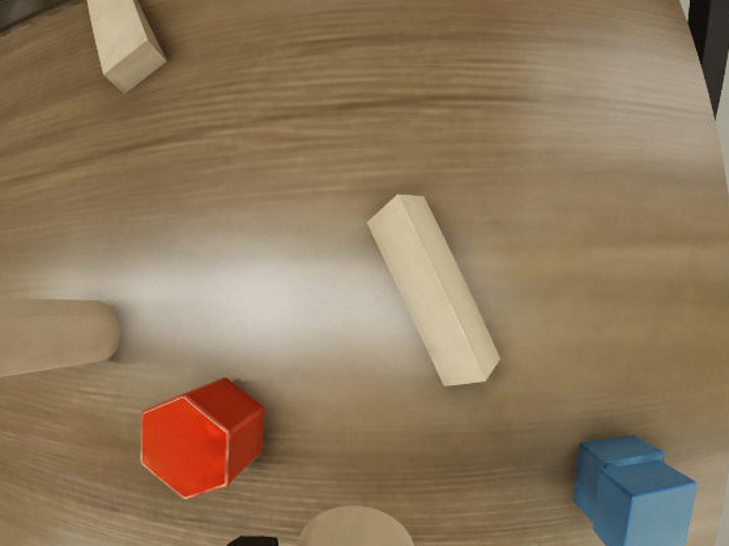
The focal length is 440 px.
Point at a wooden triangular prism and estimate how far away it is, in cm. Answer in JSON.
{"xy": [442, 315], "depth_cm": 16.4}
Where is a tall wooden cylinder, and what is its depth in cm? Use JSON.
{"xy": [13, 335], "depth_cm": 11.4}
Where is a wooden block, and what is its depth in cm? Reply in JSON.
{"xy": [127, 68], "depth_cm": 17.9}
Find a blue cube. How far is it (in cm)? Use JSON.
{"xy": [640, 504], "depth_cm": 11.8}
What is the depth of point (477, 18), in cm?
19.0
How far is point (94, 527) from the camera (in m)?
0.177
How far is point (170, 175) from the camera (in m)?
0.188
